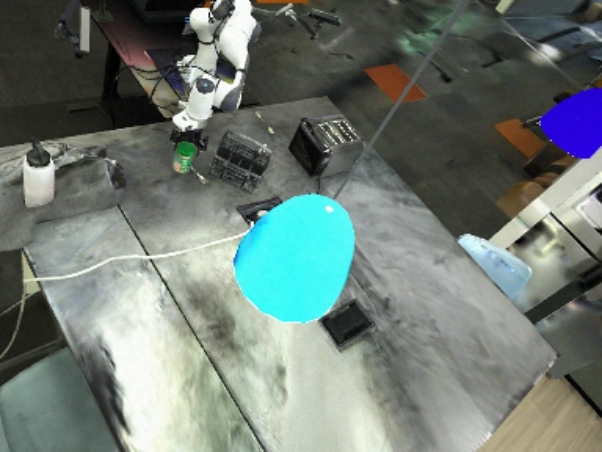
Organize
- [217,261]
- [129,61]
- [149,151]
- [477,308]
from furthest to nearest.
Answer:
[129,61]
[477,308]
[149,151]
[217,261]

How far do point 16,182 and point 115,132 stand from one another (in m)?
0.476

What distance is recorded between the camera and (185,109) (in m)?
1.770

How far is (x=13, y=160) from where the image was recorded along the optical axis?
5.471ft

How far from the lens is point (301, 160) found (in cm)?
230.2

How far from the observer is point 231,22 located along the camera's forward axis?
1832mm

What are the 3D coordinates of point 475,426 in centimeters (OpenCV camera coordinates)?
(64.1, 73.6, 178.4)

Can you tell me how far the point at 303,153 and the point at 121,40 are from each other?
1176 mm

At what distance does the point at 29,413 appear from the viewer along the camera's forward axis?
1530 millimetres

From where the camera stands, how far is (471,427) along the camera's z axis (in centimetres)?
177.1

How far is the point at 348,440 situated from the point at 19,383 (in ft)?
3.661

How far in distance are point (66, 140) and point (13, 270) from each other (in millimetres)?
987

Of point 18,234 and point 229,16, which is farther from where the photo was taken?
point 229,16

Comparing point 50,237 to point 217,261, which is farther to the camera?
point 217,261

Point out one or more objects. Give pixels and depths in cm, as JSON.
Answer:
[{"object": "grey cutlery basket", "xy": [228, 159], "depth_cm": 198.5}, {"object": "grey cloth", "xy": [88, 192], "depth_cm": 165.3}, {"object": "white water bottle", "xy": [35, 176], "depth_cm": 148.0}]

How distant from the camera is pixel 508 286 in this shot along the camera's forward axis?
2.704 metres

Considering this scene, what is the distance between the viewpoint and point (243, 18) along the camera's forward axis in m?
1.844

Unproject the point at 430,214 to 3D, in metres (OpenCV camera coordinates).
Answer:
(0.663, -0.061, 2.484)
